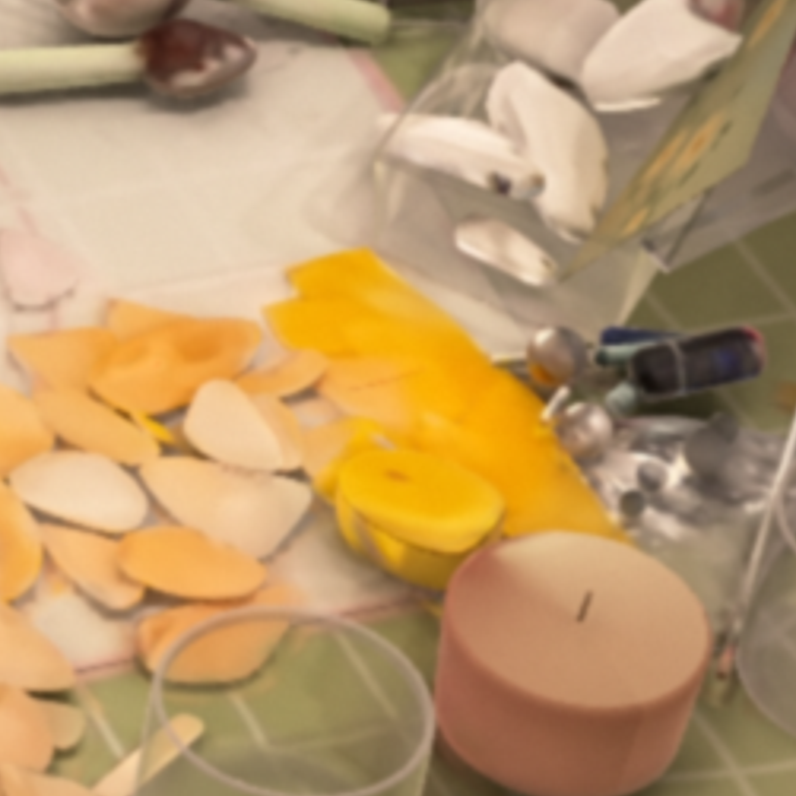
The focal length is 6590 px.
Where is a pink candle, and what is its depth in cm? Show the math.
Location: (610, 667)
Edge pixels: (441, 624), (691, 707)
Span in the image = sqrt((691 - 441)^2 + (707 - 624)^2) = 263 px
True span: about 7.2 cm
Distance from the camera = focal length * true span / span in the image = 6590 * 7.2 / 263 = 180.4 cm
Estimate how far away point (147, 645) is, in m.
1.85
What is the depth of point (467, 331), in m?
1.97
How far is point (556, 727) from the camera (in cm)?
180.0
